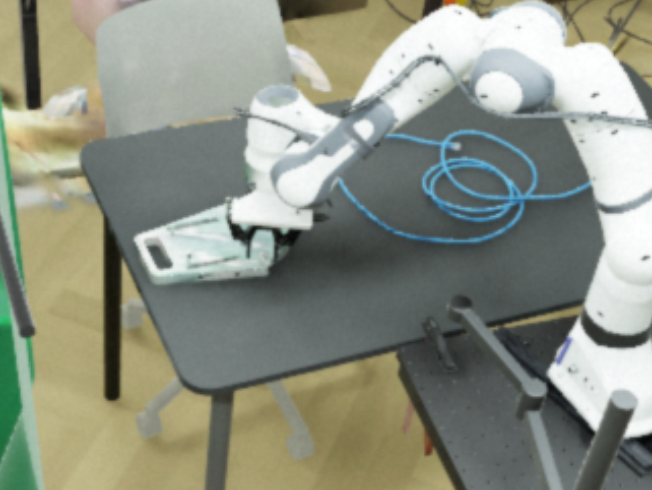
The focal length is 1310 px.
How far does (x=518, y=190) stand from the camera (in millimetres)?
2654

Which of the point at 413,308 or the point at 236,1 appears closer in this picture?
the point at 413,308

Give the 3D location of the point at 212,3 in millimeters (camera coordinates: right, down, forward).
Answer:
(-254, -540, 2955)

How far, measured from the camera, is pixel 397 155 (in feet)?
8.833

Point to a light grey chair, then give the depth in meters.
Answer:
(175, 41), 2.938 meters

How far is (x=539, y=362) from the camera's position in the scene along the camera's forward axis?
2223 millimetres

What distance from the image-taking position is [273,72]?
3047 mm

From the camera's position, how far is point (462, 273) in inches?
96.30

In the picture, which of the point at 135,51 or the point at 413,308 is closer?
the point at 413,308

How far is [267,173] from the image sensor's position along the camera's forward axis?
2176 millimetres

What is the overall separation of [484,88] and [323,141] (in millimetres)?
291

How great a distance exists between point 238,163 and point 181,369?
0.566m

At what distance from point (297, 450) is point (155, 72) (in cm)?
90.8

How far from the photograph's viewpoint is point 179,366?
86.28 inches

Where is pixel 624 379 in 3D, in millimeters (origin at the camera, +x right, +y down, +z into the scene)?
(478, 215, 2081)

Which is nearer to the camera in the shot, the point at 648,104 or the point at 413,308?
the point at 413,308

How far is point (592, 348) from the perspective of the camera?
210.5cm

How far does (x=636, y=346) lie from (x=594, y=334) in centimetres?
7.1
